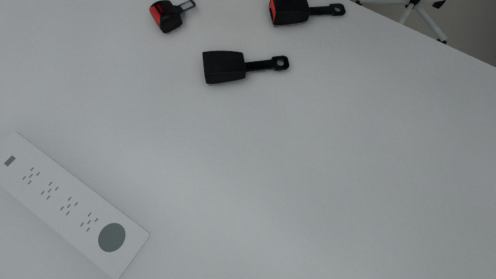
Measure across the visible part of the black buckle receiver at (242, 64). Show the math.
Real size: about 15.7 cm
Edges: (203, 68), (287, 60)
Size in the image = sqrt((287 - 203)^2 + (68 - 60)^2) = 84 px
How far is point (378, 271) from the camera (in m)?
0.28
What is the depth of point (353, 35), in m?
0.40
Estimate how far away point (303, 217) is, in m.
0.30
